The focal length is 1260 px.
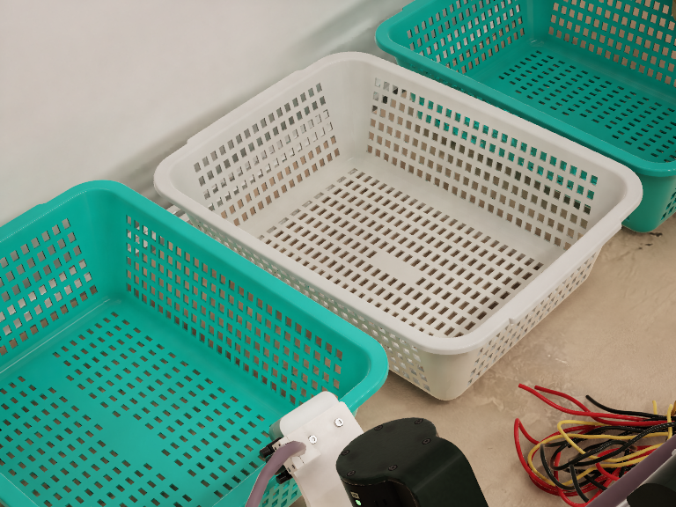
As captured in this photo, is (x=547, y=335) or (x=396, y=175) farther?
(x=396, y=175)

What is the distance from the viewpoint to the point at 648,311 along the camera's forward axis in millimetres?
1058

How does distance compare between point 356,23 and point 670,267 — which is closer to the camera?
point 670,267

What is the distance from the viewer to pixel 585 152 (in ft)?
3.450

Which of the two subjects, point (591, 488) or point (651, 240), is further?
point (651, 240)

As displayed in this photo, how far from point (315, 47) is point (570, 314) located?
0.458 metres

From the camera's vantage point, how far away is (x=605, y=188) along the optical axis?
3.423 feet

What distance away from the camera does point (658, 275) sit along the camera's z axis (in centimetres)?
109.1

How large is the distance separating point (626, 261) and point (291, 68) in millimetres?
436

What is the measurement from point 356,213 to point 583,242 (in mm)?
267

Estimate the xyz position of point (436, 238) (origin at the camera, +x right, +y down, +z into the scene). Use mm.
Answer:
(89, -13, 1134)

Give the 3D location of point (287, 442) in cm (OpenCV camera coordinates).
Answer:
(-2.8, 10.6, 70.5)

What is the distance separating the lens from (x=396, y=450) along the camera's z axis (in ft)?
2.123

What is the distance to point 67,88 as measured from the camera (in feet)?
3.753

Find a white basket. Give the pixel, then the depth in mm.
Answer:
(361, 69), 1187 mm

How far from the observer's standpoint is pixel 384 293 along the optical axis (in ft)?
3.556

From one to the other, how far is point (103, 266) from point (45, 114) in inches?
6.24

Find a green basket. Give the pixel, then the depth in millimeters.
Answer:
(655,172), 1030 millimeters

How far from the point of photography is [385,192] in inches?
46.90
